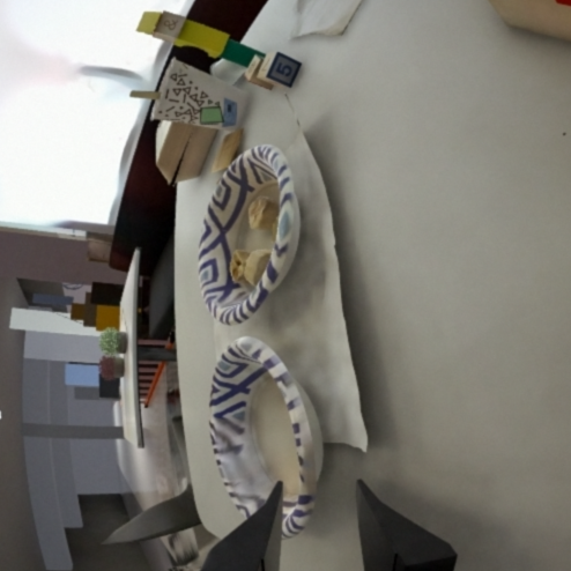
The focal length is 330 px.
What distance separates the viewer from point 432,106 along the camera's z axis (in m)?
0.15

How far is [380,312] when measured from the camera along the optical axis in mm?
175

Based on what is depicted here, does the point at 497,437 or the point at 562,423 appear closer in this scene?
the point at 562,423

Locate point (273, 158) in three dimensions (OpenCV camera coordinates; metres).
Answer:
(-0.009, -0.093, 0.228)

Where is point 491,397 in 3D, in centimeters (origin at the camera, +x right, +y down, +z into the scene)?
(8.8, 4.8, 11.4)

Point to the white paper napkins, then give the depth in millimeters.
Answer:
[317,6], 265 millimeters

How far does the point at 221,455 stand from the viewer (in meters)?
0.26

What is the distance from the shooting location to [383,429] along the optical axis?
0.532ft

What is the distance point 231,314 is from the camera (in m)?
0.24

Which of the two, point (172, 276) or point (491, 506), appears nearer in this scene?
point (491, 506)

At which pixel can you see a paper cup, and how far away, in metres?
(224,111), 0.371 metres

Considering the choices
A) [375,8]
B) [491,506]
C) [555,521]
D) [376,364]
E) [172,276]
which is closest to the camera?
[555,521]

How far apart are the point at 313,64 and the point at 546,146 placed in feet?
0.78

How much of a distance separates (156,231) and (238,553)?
1969mm

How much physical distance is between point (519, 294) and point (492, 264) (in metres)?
0.02

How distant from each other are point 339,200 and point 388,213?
4.7cm

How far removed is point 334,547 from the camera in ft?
0.57

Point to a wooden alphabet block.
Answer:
(162,31)

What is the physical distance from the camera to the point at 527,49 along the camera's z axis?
3.91 inches

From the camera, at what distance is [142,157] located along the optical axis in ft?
4.38

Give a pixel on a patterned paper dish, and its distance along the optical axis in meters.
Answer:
[239,184], 0.298 meters
